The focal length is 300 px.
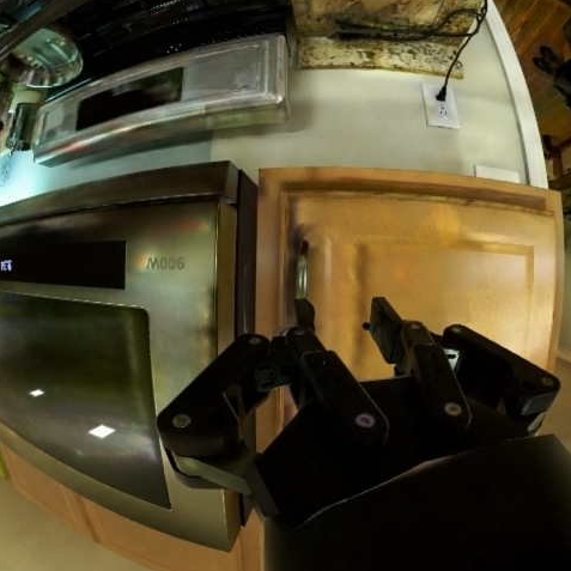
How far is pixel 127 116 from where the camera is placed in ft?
1.716

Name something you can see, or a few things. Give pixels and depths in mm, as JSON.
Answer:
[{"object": "microwave door", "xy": [49, 358], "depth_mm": 277}, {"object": "wall outlet", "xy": [439, 113], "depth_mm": 546}]

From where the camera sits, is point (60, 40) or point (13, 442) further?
point (60, 40)

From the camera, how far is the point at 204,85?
486mm

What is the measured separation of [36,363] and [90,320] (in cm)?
13.5

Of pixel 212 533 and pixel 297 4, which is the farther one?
pixel 297 4

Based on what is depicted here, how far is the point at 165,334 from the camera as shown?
23.9cm

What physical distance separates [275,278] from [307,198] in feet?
0.296

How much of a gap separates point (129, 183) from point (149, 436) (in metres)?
0.250

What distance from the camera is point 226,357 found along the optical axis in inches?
4.05

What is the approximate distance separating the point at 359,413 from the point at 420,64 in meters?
0.785

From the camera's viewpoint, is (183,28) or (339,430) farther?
(183,28)

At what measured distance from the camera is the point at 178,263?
0.766 feet

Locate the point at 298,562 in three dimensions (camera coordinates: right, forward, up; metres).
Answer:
(0.002, 0.032, -0.042)

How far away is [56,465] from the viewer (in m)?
0.286

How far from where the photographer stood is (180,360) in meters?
0.238

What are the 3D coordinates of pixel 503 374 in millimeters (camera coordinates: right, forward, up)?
(82, 89, -34)

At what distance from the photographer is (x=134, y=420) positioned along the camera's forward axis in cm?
25.6
